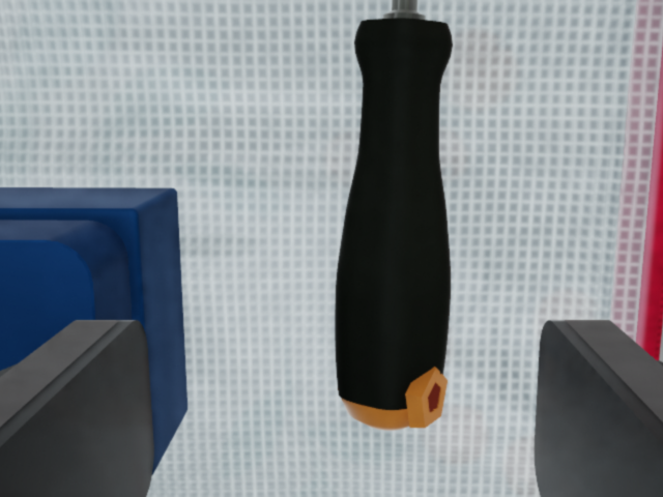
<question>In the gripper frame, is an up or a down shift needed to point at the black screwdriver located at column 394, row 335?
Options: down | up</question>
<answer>down</answer>
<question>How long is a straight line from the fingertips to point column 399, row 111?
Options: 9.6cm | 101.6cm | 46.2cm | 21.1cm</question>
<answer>9.6cm</answer>
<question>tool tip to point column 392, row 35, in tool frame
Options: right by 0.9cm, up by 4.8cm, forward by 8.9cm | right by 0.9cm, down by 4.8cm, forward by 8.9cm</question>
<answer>right by 0.9cm, up by 4.8cm, forward by 8.9cm</answer>
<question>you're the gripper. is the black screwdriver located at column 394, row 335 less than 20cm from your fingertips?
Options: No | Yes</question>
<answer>Yes</answer>
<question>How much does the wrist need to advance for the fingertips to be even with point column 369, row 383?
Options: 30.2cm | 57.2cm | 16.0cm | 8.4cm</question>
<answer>8.4cm</answer>
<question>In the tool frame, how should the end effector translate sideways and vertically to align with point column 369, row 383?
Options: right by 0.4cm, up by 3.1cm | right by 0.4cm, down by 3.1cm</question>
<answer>right by 0.4cm, down by 3.1cm</answer>
